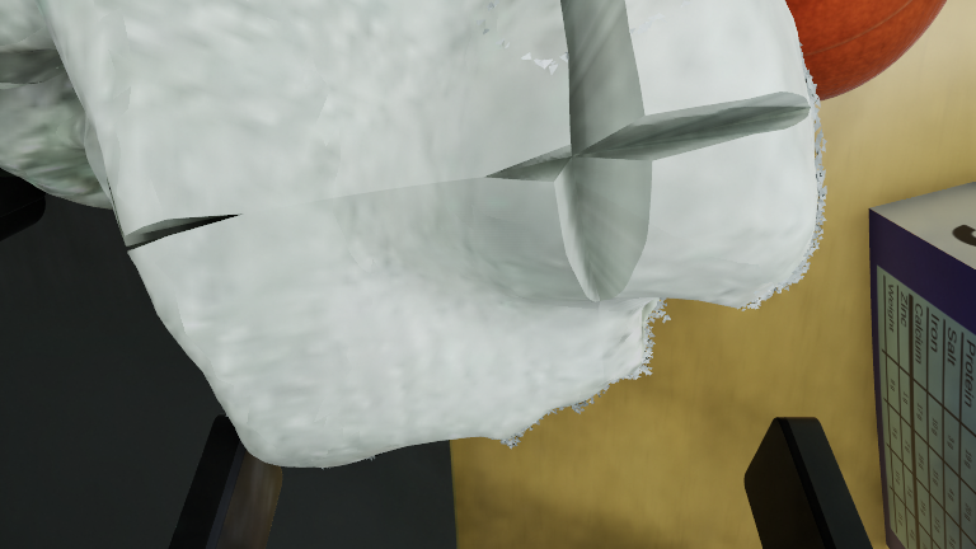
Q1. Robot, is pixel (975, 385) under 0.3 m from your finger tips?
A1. Yes.

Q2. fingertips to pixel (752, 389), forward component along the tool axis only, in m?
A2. Approximately 0.080 m.

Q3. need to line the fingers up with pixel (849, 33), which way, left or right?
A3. Right.

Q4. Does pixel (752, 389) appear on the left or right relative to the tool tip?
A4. Right.

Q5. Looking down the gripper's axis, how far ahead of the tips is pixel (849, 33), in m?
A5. Approximately 0.059 m.

